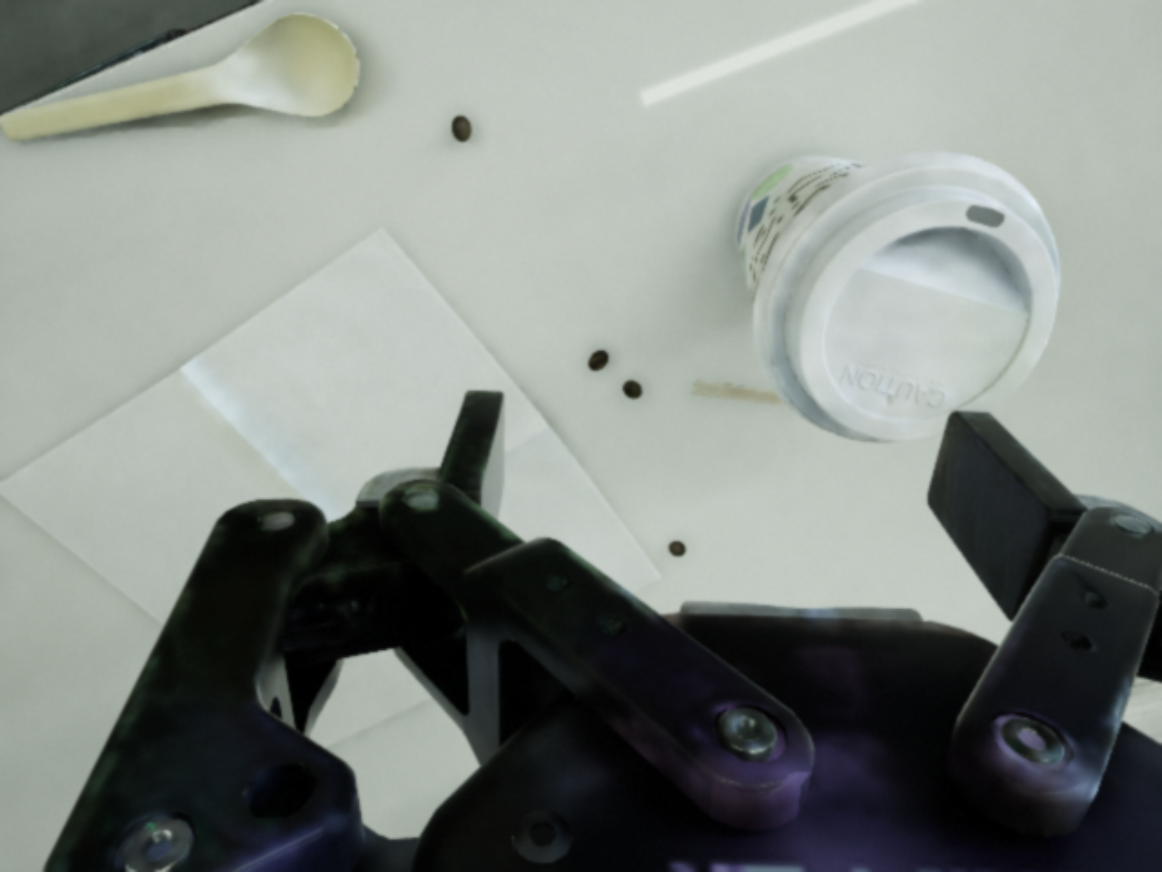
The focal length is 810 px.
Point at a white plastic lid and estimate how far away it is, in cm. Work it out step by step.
Location: (885, 336)
Opposite edges: (761, 368), (1050, 229)
Apparent span = √((1050 - 761)² + (368 - 229)²) = 321 px
Real span ≈ 9.1 cm
Distance from the camera = focal length × real span / apparent span = 810 × 9.1 / 321 = 23.0 cm
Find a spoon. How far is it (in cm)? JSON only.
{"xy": [313, 79], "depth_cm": 31.5}
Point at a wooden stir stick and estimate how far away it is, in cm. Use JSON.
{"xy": [736, 389], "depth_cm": 38.5}
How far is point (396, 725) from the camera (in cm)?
48.7
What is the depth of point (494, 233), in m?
0.348
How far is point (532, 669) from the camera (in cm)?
10.0
